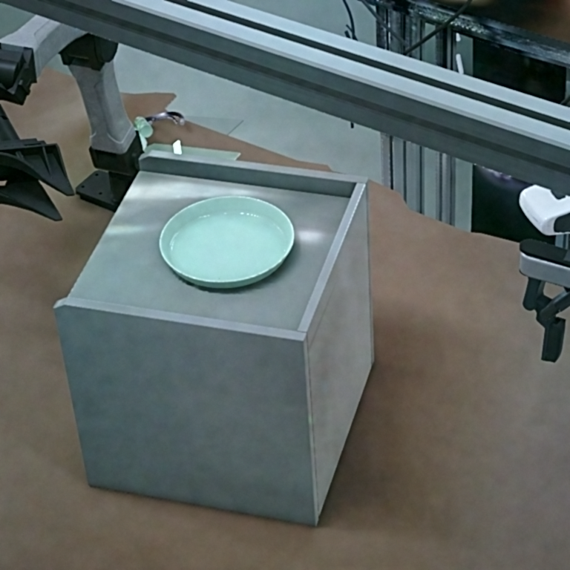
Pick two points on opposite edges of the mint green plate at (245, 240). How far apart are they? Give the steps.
Physical size ~ 18.4 cm
Edge pixels: (159, 242), (293, 242)
Size in pixels = 293 - 159 = 134 px
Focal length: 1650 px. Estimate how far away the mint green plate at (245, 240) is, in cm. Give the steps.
Depth = focal length * physical size / size in pixels = 1650 * 18.4 / 134 = 226.6 cm
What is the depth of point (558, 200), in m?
1.638
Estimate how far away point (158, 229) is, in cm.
231.4
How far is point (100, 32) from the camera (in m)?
1.219
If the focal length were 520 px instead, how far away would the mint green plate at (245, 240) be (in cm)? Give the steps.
Depth = focal length * physical size / size in pixels = 520 * 18.4 / 134 = 71.4 cm
